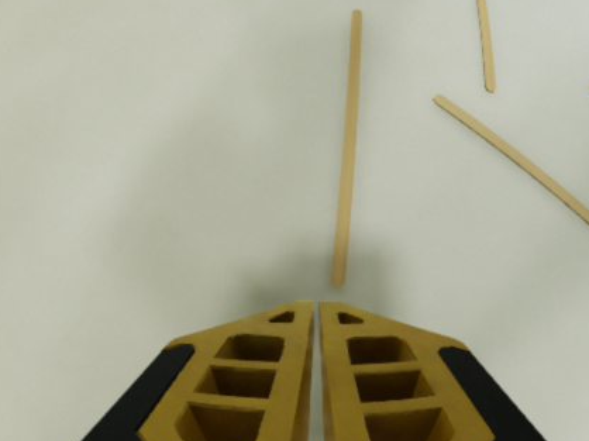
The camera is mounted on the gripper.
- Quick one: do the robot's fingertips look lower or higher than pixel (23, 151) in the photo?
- lower
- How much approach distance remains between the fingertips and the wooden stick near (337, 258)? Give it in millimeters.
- 50 mm
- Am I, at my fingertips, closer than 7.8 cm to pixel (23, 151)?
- no
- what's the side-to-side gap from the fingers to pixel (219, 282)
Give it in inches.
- left: 1.5 in
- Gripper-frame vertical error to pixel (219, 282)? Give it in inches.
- down: 1.2 in
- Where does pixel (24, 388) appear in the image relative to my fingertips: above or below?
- below
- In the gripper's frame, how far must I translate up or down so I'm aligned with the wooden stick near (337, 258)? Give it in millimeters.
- down: 20 mm
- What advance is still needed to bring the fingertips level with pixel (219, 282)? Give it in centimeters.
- 4.6 cm
